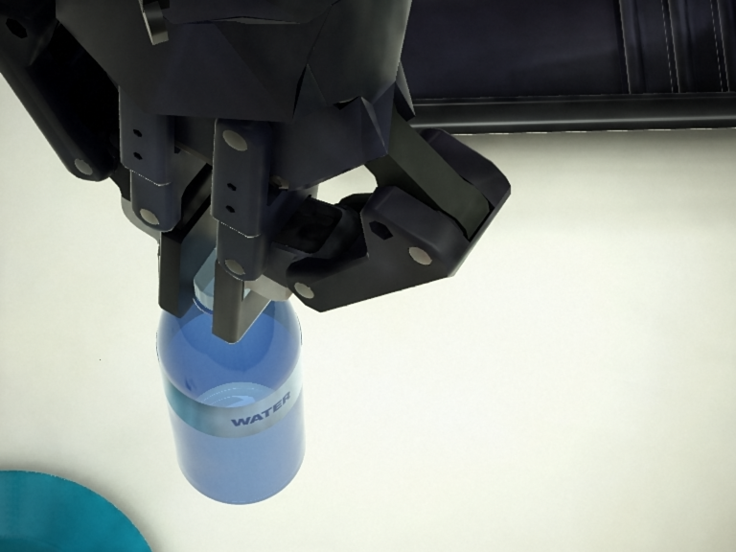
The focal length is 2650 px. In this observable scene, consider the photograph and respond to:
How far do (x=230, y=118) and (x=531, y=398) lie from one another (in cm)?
34.9

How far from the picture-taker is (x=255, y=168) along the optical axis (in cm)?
56.5

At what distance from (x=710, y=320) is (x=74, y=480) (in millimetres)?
215

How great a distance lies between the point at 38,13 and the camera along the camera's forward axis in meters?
0.580

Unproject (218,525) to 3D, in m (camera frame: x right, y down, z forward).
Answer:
(-0.047, 0.079, 0.837)

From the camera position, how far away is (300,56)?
51.5cm

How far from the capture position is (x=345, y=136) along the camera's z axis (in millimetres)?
548

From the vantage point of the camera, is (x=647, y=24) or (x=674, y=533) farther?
(x=647, y=24)

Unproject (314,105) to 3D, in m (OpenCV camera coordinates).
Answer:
(-0.011, -0.034, 0.530)

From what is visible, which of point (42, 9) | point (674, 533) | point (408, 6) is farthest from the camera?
point (674, 533)

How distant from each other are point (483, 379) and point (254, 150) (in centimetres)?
31.7

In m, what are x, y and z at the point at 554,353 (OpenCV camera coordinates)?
(0.061, 0.025, 0.870)

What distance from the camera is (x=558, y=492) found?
0.847 meters

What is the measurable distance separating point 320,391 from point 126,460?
67mm

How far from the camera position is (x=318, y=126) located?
0.551 m

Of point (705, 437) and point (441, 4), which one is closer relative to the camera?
point (705, 437)

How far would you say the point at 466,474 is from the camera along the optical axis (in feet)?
2.784

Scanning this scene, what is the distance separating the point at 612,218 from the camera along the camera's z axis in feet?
2.931

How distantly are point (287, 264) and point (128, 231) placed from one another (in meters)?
0.283

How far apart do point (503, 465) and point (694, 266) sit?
0.322ft

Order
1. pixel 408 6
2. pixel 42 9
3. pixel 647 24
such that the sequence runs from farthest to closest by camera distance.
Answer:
pixel 647 24
pixel 42 9
pixel 408 6

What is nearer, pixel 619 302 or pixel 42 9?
pixel 42 9

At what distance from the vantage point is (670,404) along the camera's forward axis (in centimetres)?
86.3
